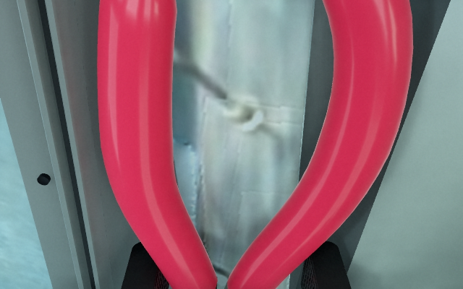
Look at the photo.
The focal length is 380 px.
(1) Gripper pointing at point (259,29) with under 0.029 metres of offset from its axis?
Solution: No.
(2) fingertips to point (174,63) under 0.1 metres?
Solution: Yes.
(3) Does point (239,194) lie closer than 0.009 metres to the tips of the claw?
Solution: No.
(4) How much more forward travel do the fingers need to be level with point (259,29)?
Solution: Looks like 0.015 metres.
